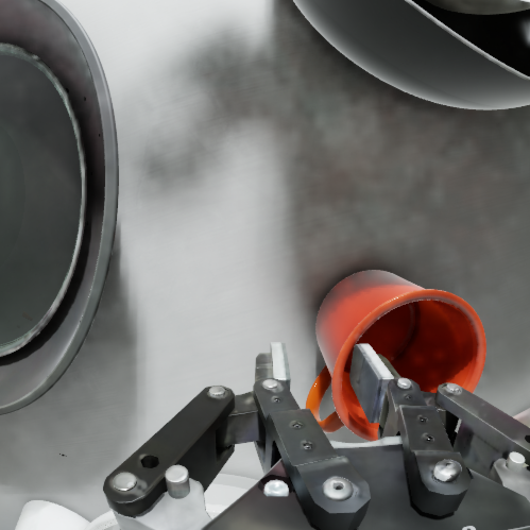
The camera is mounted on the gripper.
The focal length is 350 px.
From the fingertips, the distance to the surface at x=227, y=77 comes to eighteen centimetres.
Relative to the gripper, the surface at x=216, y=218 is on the left.
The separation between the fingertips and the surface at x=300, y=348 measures eight centimetres.
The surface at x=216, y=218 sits twenty-two centimetres from the camera.
